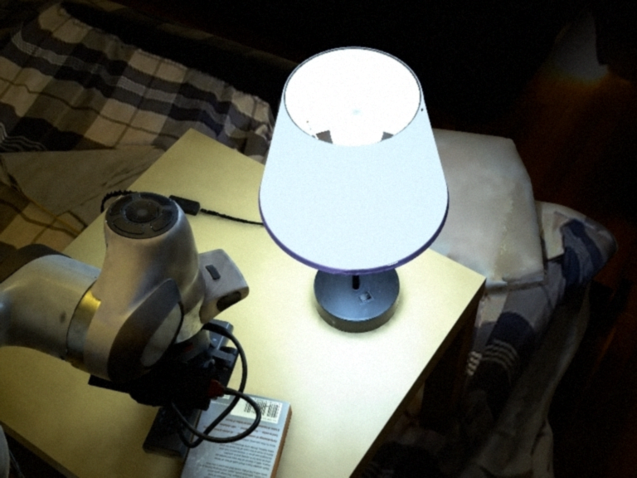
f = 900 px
What's the range from the camera to the lamp @ (x=392, y=204), in centimeters? About 96.5 centimeters from the camera.
In this photo, does the spot at (x=85, y=310) lie less than 50 centimeters from the point the shot was taken from? no
Is the spot at (x=336, y=234) set back farther from the camera than the spot at (x=217, y=177)? no
How far is the spot at (x=200, y=190) from me, looking through this camera, in centimeters? About 141.1 centimeters.
